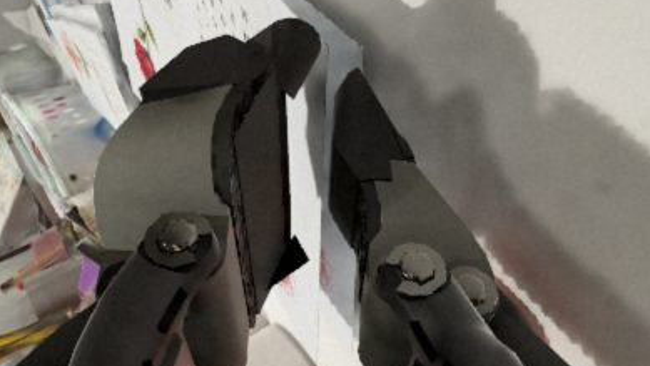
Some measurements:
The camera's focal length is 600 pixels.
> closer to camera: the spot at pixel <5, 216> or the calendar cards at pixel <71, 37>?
Between the spot at pixel <5, 216> and the calendar cards at pixel <71, 37>, the one that comes first in depth is the calendar cards at pixel <71, 37>.
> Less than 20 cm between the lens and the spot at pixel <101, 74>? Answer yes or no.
No
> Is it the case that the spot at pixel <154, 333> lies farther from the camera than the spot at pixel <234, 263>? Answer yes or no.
No
